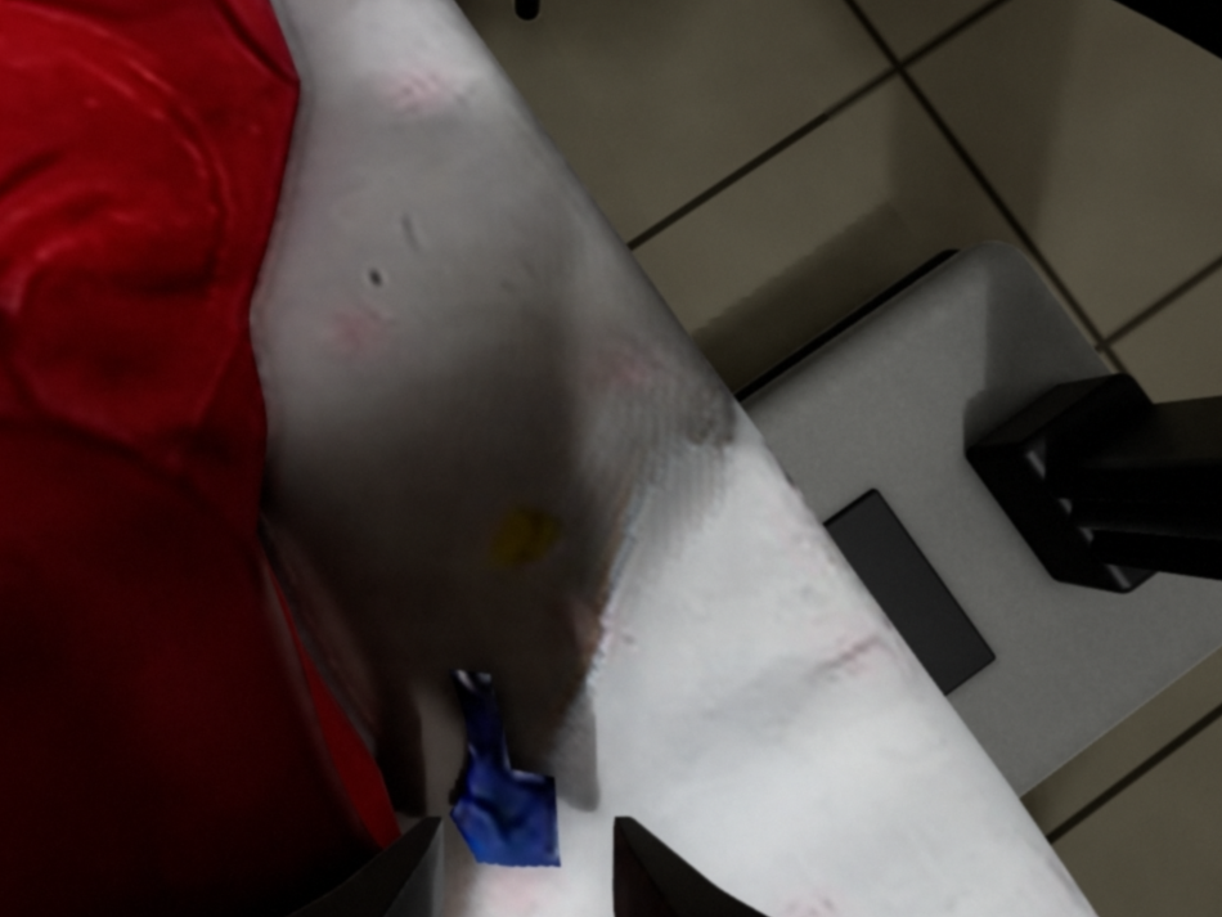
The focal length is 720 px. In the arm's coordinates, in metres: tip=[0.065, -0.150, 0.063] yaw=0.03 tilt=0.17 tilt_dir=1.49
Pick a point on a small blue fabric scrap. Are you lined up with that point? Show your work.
Small blue fabric scrap: at (484, 810)
Where the gripper would land: (527, 830)
Gap right in the image ≈ -0.007 m
Gap up in the image ≈ 0.003 m
Image right, in the arm's axes = (cos(yaw), sin(yaw)) = (cos(0.03), sin(0.03)) = (1.000, 0.030)
Image up, in the arm's axes = (-sin(yaw), cos(yaw)) = (-0.030, 1.000)
Move = gap right · image right + gap up · image up = -0.007 · (1.000, 0.030) + 0.003 · (-0.030, 1.000) = (-0.007, 0.003) m
Goal = tip + move = (0.065, -0.150) + (-0.007, 0.003) = (0.058, -0.147) m
Distance to move = √((-0.007)² + 0.003²) = 0.008 m
Lined up (within 0.02 m)? 0.008 < 0.02, so yes
